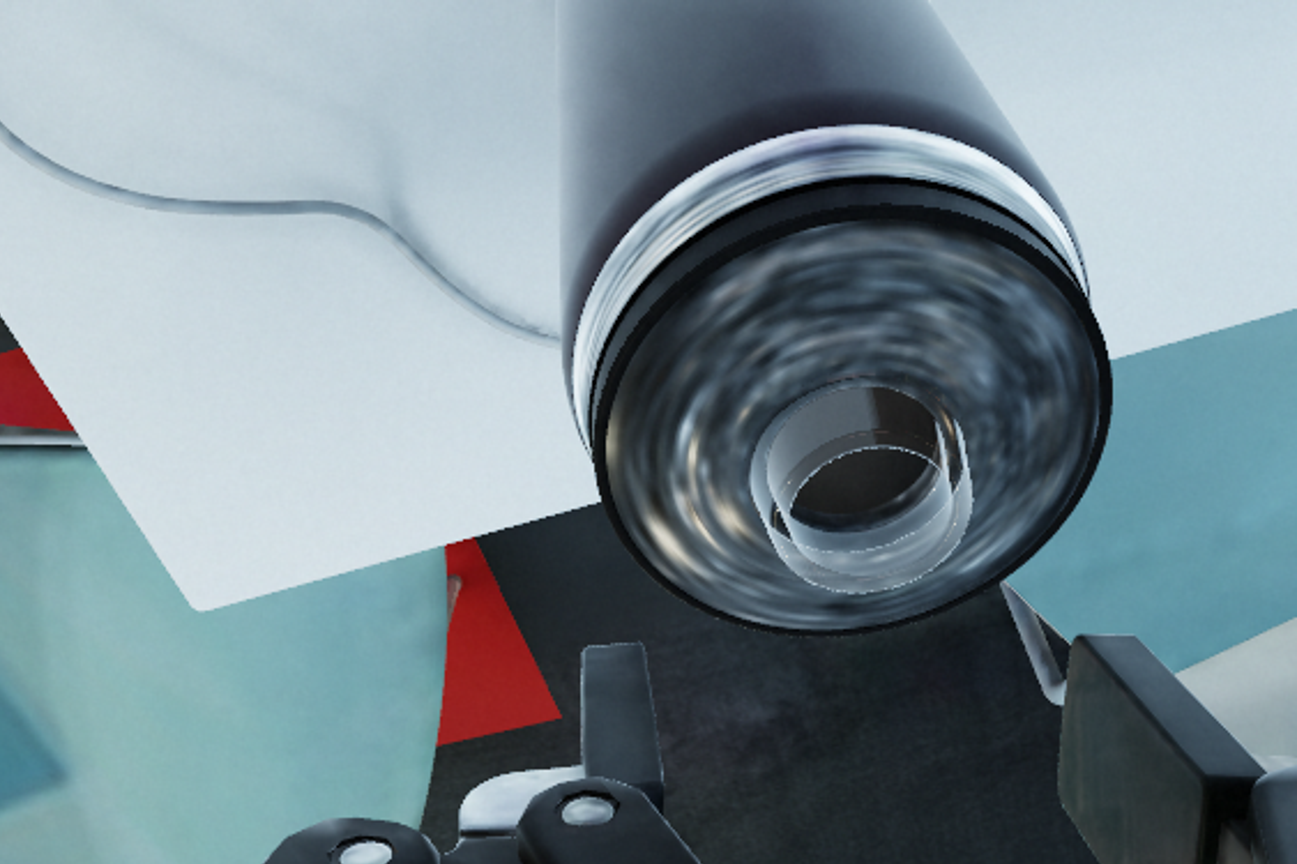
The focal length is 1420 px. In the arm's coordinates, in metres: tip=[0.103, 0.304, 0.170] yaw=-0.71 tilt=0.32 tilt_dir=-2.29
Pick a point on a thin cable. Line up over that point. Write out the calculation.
Thin cable: at (220, 206)
Going straight down, the gripper lands at: (683, 13)
Error right in the image ≈ -0.124 m
Error up in the image ≈ -0.041 m
Image right, in the arm's axes = (cos(yaw), sin(yaw)) = (cos(-0.71), sin(-0.71)) = (0.758, -0.652)
Image up, in the arm's axes = (-sin(yaw), cos(yaw)) = (0.652, 0.758)
Move = error right * image right + error up * image up = -0.124 * (0.758, -0.652) + (-0.041) * (0.652, 0.758) = (-0.121, 0.050) m
Goal = tip + move = (0.103, 0.304) + (-0.121, 0.050) = (-0.018, 0.354) m
Length of the move = sqrt((-0.121)^2 + 0.050^2) = 0.131 m
Lined up to begin with (within 0.02 m)? 0.131 >= 0.02, so no
